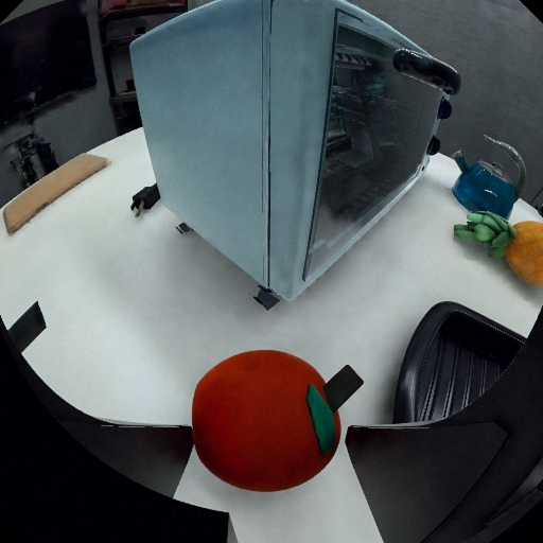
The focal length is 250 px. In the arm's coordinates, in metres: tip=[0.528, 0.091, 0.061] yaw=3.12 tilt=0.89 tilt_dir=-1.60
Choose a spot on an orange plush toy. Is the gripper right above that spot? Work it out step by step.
Orange plush toy: at (493, 227)
Spot straight below the gripper: (269, 441)
Offset right in the image ≈ 0.272 m
Offset up in the image ≈ 0.177 m
Image right, in the arm's axes = (cos(yaw), sin(yaw)) = (cos(3.12), sin(3.12)) = (-1.000, 0.022)
Image up, in the arm's axes = (-sin(yaw), cos(yaw)) = (-0.022, -1.000)
Move = offset right × image right + offset up × image up = 0.272 × (-1.000, 0.022) + 0.177 × (-0.022, -1.000) = (-0.276, -0.171) m
Goal = tip + move = (0.528, 0.091) + (-0.276, -0.171) = (0.252, -0.080) m
Distance to move = √((-0.276)² + (-0.171)²) = 0.325 m
Lined up (within 0.02 m)? 0.325 ≥ 0.02, so no
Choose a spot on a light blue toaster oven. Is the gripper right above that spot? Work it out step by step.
Light blue toaster oven: at (347, 97)
Spot straight below the gripper: (269, 441)
Offset right in the image ≈ 0.033 m
Offset up in the image ≈ 0.103 m
Image right, in the arm's axes = (cos(yaw), sin(yaw)) = (cos(3.12), sin(3.12)) = (-1.000, 0.022)
Image up, in the arm's axes = (-sin(yaw), cos(yaw)) = (-0.022, -1.000)
Move = offset right × image right + offset up × image up = 0.033 × (-1.000, 0.022) + 0.103 × (-0.022, -1.000) = (-0.035, -0.102) m
Goal = tip + move = (0.528, 0.091) + (-0.035, -0.102) = (0.493, -0.011) m
Distance to move = √((-0.035)² + (-0.102)²) = 0.108 m
Lined up (within 0.02 m)? 0.108 ≥ 0.02, so no
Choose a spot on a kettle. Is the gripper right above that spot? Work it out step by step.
Kettle: at (474, 188)
Spot straight below the gripper: (269, 441)
Offset right in the image ≈ 0.327 m
Offset up in the image ≈ 0.288 m
Image right, in the arm's axes = (cos(yaw), sin(yaw)) = (cos(3.12), sin(3.12)) = (-1.000, 0.022)
Image up, in the arm's axes = (-sin(yaw), cos(yaw)) = (-0.022, -1.000)
Move = offset right × image right + offset up × image up = 0.327 × (-1.000, 0.022) + 0.288 × (-0.022, -1.000) = (-0.333, -0.281) m
Goal = tip + move = (0.528, 0.091) + (-0.333, -0.281) = (0.195, -0.190) m
Distance to move = √((-0.333)² + (-0.281)²) = 0.436 m
Lined up (within 0.02 m)? 0.436 ≥ 0.02, so no
